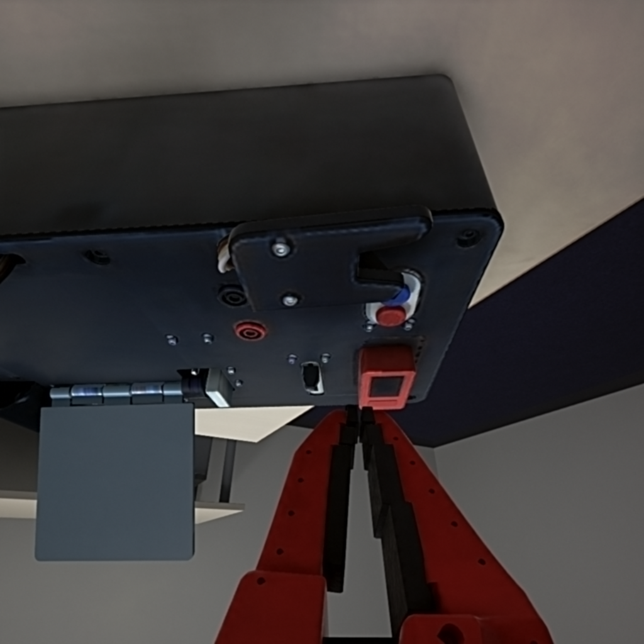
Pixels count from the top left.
Can you estimate how far pixel x=413, y=599 is from the black task board box @ x=106, y=249? Reply in plain English.
Between the black task board box @ x=106, y=249 and pixel x=413, y=599, the distance is 12.6 centimetres.

Checking: how far is pixel x=413, y=599 from my camera right now? Reply in plain English.
The camera is separated from pixel x=413, y=599 by 8.0 centimetres.

Determine whether pixel x=322, y=594 is positioned farther from the camera than the black task board box @ x=106, y=249.
no

Pixel x=224, y=70 is how far from the camera? Reply in plain English.
Measured from the camera, pixel x=224, y=70 is 14.5 centimetres away.

Find the distance between pixel x=521, y=92 and the camera. Reply in plain English.
Looking through the camera, pixel x=521, y=92 is about 15.2 centimetres away.

From the camera, how far is pixel x=486, y=28? Reply in plain English.
In camera coordinates, pixel x=486, y=28 has a depth of 13.4 centimetres.

Depth comparison between pixel x=616, y=299 and pixel x=539, y=183: which is farther? Reply in plain English.
Of pixel x=616, y=299 and pixel x=539, y=183, the one with the larger depth is pixel x=616, y=299.

How far is pixel x=224, y=70 located from pixel x=521, y=92? Reply in plain English.
A straight line from pixel x=224, y=70 to pixel x=521, y=92 would be 12.1 centimetres long.

